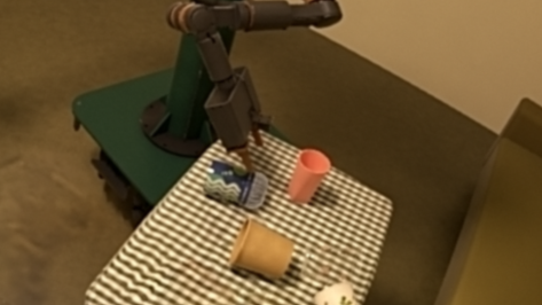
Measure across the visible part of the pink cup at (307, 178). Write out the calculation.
Physical size ≈ 11.0 cm
Edge pixels: (300, 202), (317, 151)
Size in the image = √((317 - 300)² + (202 - 151)²) = 54 px
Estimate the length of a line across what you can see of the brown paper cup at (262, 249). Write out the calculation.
Physical size ≈ 7.6 cm
Edge pixels: (254, 271), (270, 230)
Size in the image = √((270 - 254)² + (271 - 230)²) = 44 px
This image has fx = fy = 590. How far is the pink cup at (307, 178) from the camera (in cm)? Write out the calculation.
Distance = focal length · physical size / size in the image = 590 · 11.0 / 54 = 120.2 cm
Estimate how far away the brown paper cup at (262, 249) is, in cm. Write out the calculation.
Distance = focal length · physical size / size in the image = 590 · 7.6 / 44 = 101.9 cm
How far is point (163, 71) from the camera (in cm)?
182.0
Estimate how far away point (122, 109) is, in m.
1.639
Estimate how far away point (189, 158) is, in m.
1.556
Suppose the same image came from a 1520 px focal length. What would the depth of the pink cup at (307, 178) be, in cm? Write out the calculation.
Distance = focal length · physical size / size in the image = 1520 · 11.0 / 54 = 309.6 cm
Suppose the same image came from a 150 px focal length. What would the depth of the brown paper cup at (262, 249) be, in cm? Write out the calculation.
Distance = focal length · physical size / size in the image = 150 · 7.6 / 44 = 25.9 cm
